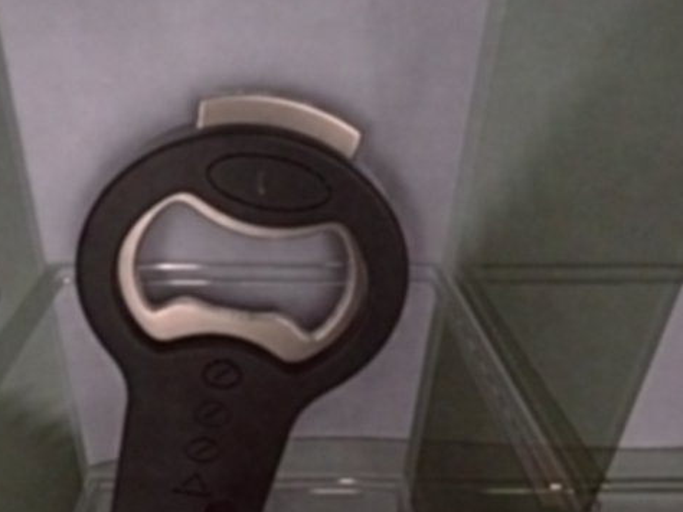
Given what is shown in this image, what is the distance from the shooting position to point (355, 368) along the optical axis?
0.270 feet

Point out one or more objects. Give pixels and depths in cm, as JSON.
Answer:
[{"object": "black bottle opener", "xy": [188, 395], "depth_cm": 8.1}]

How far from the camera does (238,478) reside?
9.1cm

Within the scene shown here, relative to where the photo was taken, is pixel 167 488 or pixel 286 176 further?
pixel 167 488

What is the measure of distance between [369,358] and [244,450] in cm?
2.6

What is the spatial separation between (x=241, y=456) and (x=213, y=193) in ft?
0.151

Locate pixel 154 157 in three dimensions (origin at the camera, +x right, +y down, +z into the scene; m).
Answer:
(-0.022, -0.012, 0.061)

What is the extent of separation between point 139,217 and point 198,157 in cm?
1.1

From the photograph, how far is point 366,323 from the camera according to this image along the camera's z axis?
0.078 meters

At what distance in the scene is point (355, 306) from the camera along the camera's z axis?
80mm

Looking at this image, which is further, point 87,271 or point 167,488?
point 167,488

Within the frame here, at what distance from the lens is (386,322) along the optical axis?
0.258ft

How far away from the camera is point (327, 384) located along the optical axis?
0.083 meters

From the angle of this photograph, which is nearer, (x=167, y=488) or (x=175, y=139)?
(x=175, y=139)

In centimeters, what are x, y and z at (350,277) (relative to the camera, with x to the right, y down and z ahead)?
(0.1, 0.3, 7.7)

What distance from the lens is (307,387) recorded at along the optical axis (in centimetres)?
8.3

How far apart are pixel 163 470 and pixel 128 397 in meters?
0.016

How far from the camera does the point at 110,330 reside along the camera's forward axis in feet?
0.240
